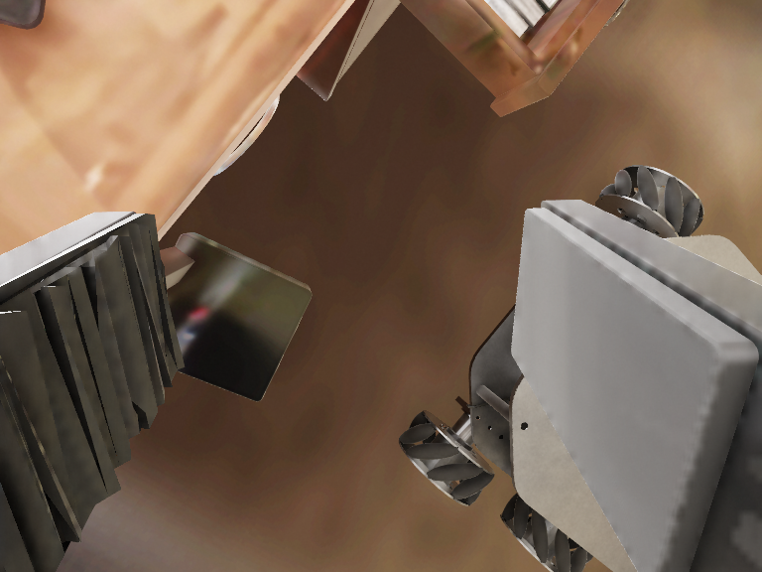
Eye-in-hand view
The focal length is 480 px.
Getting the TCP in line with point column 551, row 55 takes 18.0 centimeters to the right and 5.8 centimeters up.
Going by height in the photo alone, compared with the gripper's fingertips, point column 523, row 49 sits higher.
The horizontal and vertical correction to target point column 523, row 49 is 15.3 centimeters to the right and 6.2 centimeters up.
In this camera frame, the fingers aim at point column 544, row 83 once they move up.
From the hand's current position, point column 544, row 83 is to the right.
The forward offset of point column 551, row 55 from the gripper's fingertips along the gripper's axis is 40.3 centimeters.
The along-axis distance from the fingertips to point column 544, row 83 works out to 38.7 centimeters.
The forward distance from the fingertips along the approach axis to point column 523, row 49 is 39.9 centimeters.
